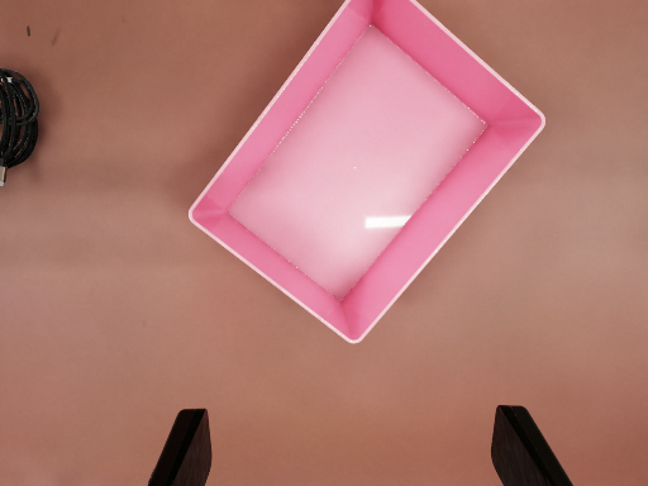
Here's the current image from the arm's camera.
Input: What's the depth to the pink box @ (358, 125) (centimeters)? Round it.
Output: about 54 cm
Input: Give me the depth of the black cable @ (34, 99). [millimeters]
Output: about 505 mm
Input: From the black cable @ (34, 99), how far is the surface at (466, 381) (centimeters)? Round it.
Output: about 68 cm
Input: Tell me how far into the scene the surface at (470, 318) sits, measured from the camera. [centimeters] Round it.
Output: about 59 cm
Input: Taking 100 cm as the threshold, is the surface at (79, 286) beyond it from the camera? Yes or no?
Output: no
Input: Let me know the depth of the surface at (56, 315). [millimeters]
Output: about 576 mm
